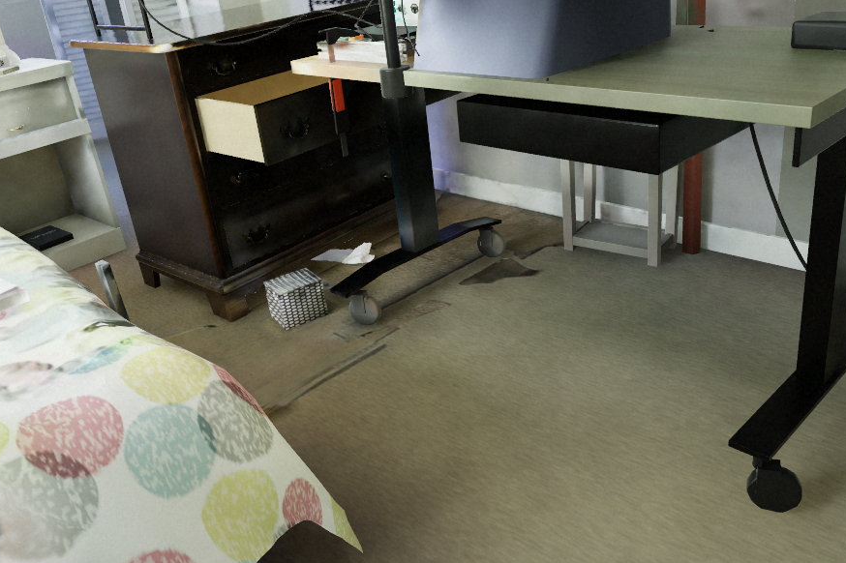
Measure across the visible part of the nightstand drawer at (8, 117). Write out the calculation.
True span ≈ 14.5 cm
Edges: (1, 90), (14, 136)
Span in pixels = sqrt((14 - 1)^2 + (136 - 90)^2) = 48 px
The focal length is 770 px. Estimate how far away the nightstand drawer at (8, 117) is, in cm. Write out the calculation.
Depth = focal length * true span / span in pixels = 770 * 14.5 / 48 = 232.6 cm
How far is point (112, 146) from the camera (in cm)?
232.3
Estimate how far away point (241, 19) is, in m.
2.210
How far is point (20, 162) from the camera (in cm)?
281.3
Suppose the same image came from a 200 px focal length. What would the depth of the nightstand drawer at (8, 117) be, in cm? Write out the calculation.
Depth = focal length * true span / span in pixels = 200 * 14.5 / 48 = 60.4 cm
